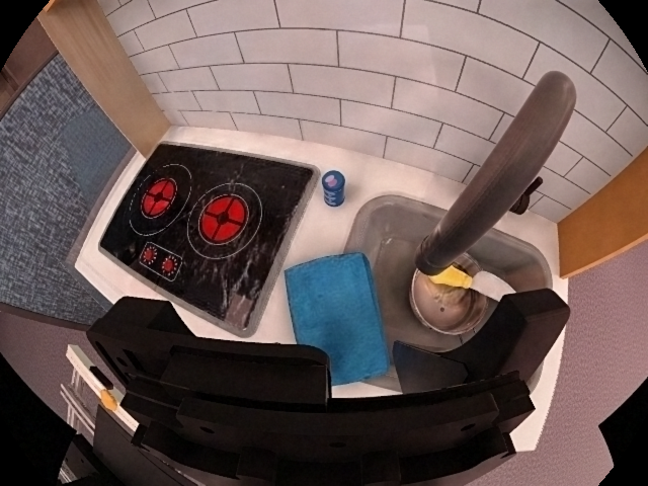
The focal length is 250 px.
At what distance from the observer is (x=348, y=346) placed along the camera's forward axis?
19.1cm

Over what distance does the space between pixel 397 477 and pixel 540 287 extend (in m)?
0.300

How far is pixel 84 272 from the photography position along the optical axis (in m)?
0.249

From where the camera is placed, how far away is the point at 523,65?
110mm

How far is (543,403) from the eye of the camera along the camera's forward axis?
0.157m

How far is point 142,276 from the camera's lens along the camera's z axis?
0.236 meters

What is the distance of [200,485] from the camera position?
58.3cm

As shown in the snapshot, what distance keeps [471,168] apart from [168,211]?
0.352m

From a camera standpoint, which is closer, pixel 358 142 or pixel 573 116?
pixel 573 116

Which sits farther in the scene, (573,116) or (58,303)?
(58,303)

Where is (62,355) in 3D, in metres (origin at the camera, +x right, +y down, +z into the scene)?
(-1.516, 0.654, 0.780)

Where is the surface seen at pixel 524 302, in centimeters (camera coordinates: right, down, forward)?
(4.8, 1.4, 4.5)

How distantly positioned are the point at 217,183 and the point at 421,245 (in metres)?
0.237

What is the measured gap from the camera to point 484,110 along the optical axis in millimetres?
165

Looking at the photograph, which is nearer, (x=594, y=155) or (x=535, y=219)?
(x=594, y=155)

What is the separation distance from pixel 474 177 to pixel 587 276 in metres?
1.462

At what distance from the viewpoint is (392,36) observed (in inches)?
5.50
